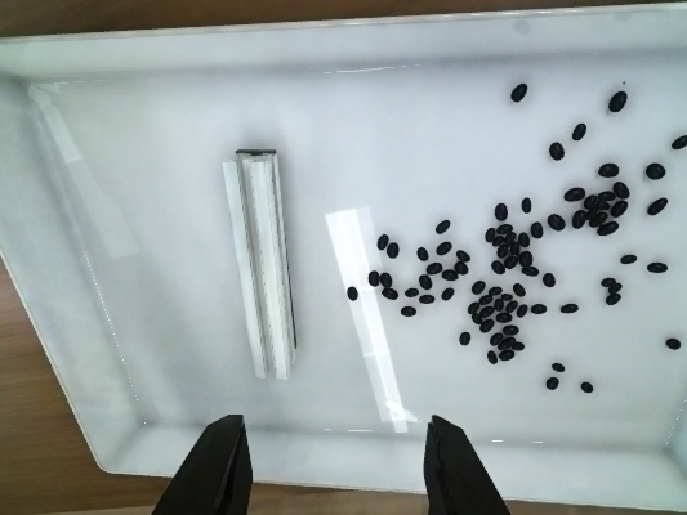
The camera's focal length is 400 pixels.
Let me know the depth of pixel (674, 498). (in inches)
Maybe 8.9 inches.
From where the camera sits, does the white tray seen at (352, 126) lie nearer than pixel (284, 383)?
Yep.
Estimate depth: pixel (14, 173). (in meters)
It's about 0.199 meters away.
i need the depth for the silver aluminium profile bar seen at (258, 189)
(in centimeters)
Roughly 17.7 centimeters from the viewpoint.
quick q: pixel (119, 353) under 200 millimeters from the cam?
Nope.
